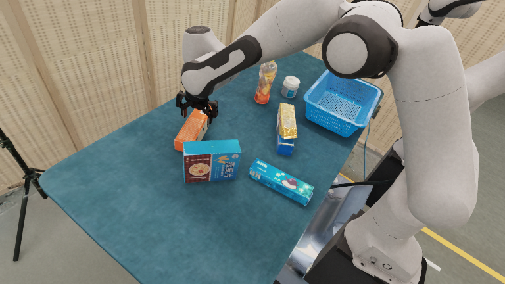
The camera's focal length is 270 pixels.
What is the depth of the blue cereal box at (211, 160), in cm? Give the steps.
Physical size ≈ 16.5 cm
Edges: (183, 162), (239, 159)
Size in pixels = √((239 - 183)² + (162 - 159)²) = 56 px
Depth = focal length · physical size / size in pixels = 270 · 16.5 / 56 = 79.6 cm
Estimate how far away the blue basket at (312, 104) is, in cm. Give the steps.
Physical size ≈ 27.1 cm
Edges: (309, 88), (370, 117)
Size in pixels = √((370 - 309)² + (117 - 88)²) = 68 px
Depth = focal length · physical size / size in pixels = 270 · 27.1 / 68 = 107.6 cm
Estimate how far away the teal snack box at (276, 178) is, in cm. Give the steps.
Physical size ≈ 21.3 cm
Edges: (251, 165), (310, 197)
Size in pixels = √((310 - 251)² + (197 - 165)²) = 67 px
Depth = focal length · physical size / size in pixels = 270 · 21.3 / 67 = 85.8 cm
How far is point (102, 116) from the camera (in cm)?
157.9
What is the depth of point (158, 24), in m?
1.447
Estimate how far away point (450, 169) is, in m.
0.465
